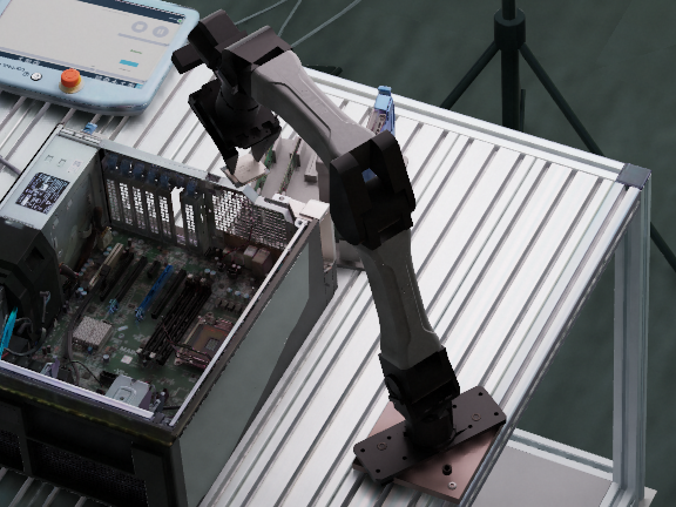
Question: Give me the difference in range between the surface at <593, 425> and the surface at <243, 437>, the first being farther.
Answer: Around 1.05 m.

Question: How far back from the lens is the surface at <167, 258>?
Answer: Around 4.58 m.

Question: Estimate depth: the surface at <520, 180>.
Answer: Around 4.68 m.

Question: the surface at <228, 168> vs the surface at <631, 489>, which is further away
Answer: The surface at <631, 489>.

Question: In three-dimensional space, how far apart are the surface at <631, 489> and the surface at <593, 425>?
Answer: Around 0.30 m.

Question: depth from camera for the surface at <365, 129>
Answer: Around 4.10 m.

